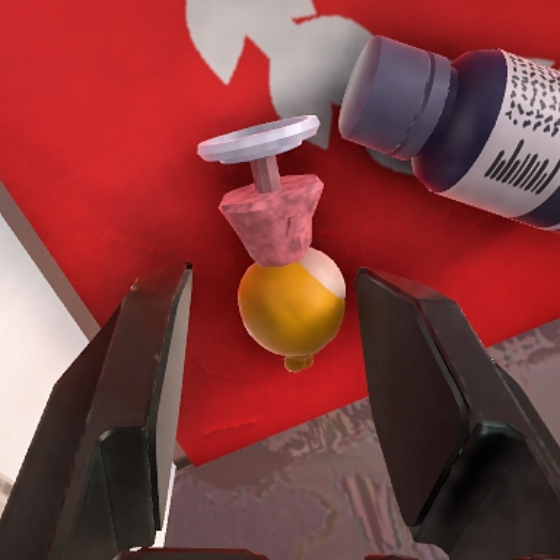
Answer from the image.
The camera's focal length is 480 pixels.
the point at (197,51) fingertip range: 0.050m
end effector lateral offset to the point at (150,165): left by 0.028m
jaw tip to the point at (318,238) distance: 0.013m
